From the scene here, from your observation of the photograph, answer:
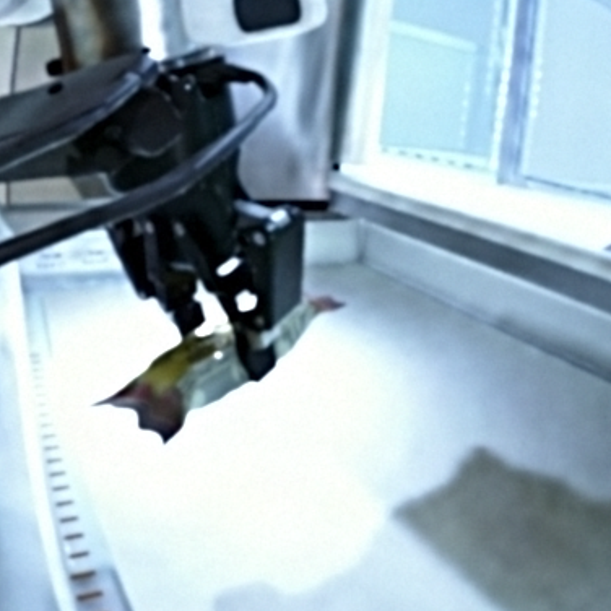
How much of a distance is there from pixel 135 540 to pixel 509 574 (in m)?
0.214

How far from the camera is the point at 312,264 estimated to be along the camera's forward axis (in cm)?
82.6

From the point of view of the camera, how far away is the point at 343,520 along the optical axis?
1.021ft

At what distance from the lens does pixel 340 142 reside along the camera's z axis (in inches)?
15.41

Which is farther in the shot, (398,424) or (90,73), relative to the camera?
(398,424)

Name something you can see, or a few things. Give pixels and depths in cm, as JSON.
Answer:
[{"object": "packet", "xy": [176, 385], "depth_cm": 27.4}]

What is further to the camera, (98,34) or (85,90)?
(98,34)

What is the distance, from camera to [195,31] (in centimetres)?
20.3

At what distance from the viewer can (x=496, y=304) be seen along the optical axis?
63.4 cm

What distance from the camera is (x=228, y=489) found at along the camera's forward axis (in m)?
0.331

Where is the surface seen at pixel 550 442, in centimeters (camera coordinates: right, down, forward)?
(19.6, 11.6, 39.4)

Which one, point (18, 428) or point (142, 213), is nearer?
point (18, 428)

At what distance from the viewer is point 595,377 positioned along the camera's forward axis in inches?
19.92

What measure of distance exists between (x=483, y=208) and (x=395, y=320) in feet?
1.114

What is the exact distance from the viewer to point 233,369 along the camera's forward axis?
0.295 meters

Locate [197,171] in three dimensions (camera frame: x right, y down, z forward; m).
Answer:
(-0.026, -0.032, 0.123)

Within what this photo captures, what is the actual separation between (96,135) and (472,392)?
41.8 cm

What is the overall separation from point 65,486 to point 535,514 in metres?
0.306
